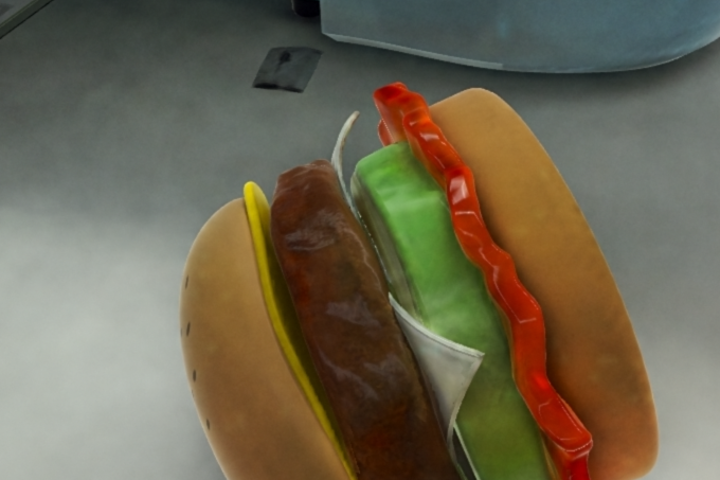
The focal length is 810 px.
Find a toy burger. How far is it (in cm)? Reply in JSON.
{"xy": [287, 386], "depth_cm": 10.7}
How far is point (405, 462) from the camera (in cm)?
10.6
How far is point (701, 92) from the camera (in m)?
0.242
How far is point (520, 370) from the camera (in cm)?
9.9
